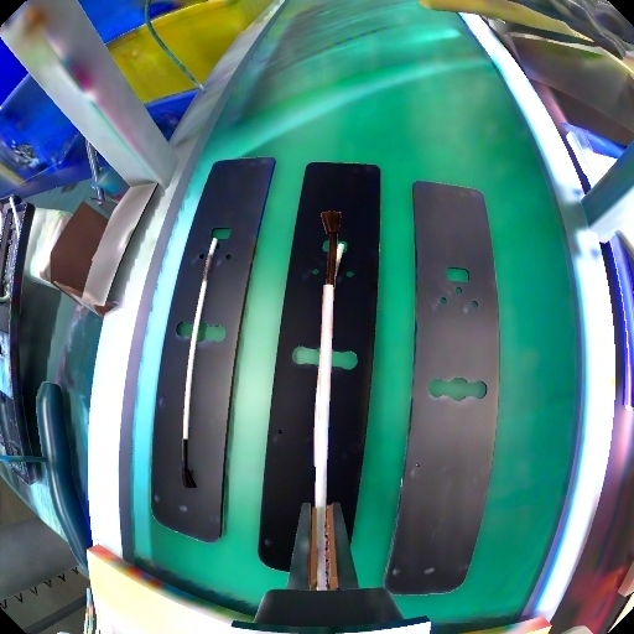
Lateral offset direction of the small brown box located at (x=78, y=250) relative to the TCP: left or right?

Should be left.

How far ahead of your fingertips is the small brown box located at (x=78, y=250), counting only the way the gripper faces, in cm?

Around 14.8cm to go.

how much to nudge the hand left or right for the black cover located at (x=198, y=512)
Answer in cm.

From here, 10.1cm to the left.

I'd like to know the vertical offset, gripper frame, from my fingers' line to the small brown box located at (x=78, y=250). Answer in cm.

17.8cm up.

What distance along the pointing axis separates the jaws from the black cover located at (x=198, y=512), in cm?

Something like 7.9cm.

